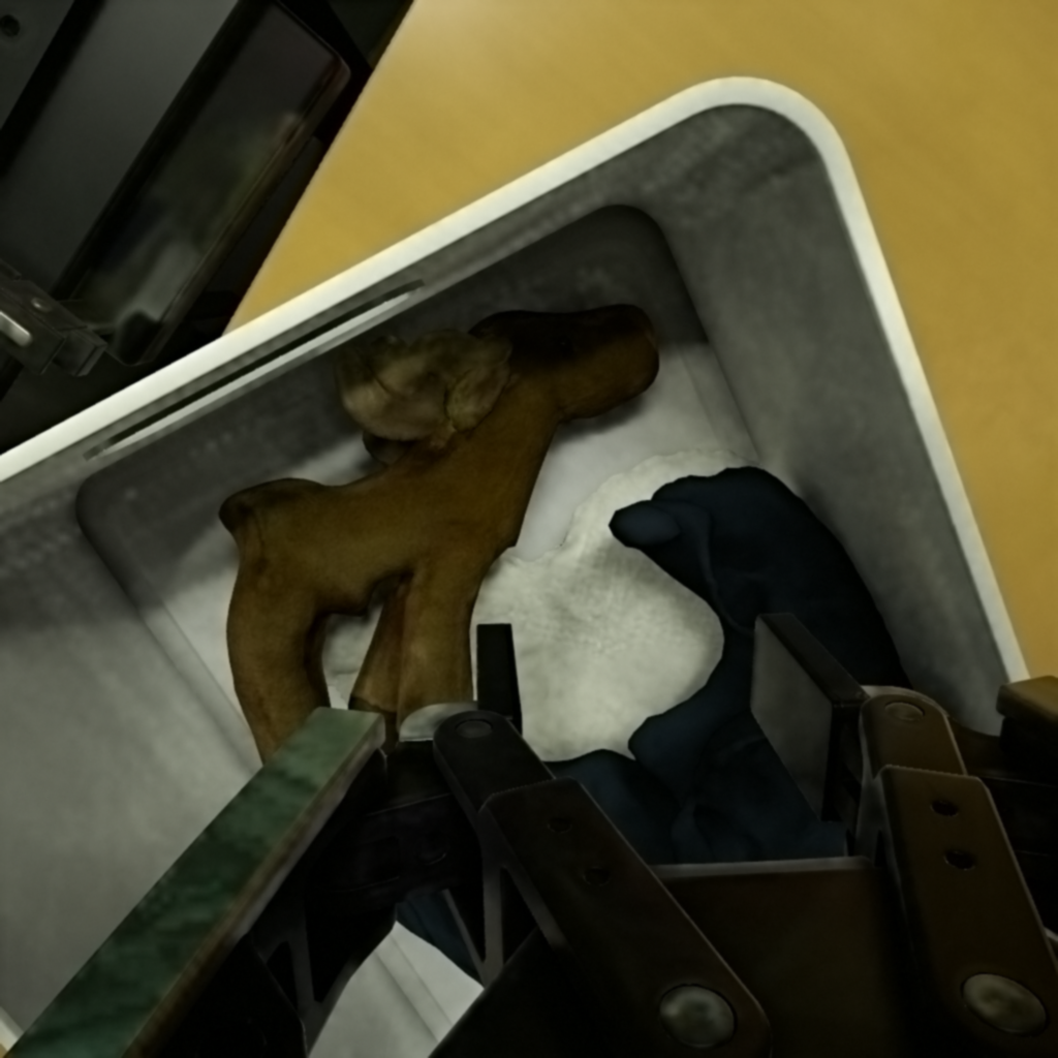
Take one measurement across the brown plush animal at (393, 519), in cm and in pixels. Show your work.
Real size ≈ 18.2 cm
Edges: (259, 756), (513, 310)
Size in pixels = √((513 − 259)² + (756 − 310)²) = 513 px
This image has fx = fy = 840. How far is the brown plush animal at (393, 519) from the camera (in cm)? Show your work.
Distance = focal length × real size / size in pixels = 840 × 18.2 / 513 = 29.8 cm
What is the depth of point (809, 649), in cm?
14.8
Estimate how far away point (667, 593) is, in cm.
34.9
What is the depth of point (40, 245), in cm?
30.9
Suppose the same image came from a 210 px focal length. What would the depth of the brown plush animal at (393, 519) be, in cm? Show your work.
Distance = focal length × real size / size in pixels = 210 × 18.2 / 513 = 7.5 cm
